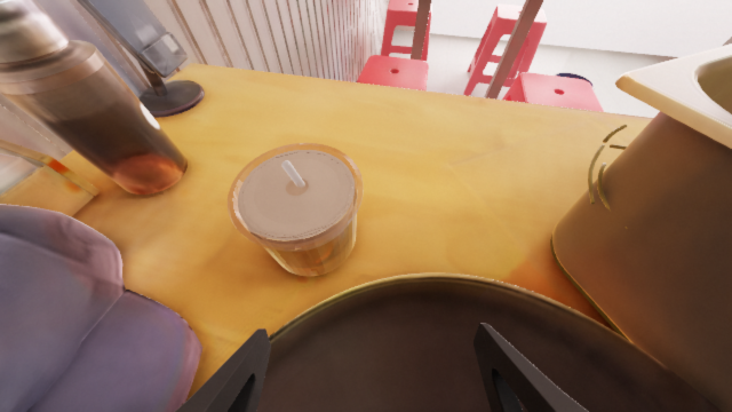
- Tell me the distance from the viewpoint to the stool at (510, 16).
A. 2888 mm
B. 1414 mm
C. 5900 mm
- B
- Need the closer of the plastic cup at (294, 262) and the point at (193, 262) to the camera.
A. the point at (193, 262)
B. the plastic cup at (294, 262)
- B
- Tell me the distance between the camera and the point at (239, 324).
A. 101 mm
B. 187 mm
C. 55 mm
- B
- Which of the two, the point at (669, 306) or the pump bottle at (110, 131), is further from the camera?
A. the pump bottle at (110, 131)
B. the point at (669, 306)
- A
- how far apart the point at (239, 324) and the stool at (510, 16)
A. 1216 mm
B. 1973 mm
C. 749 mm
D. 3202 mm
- B
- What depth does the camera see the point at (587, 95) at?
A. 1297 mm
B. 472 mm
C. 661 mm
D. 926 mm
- D
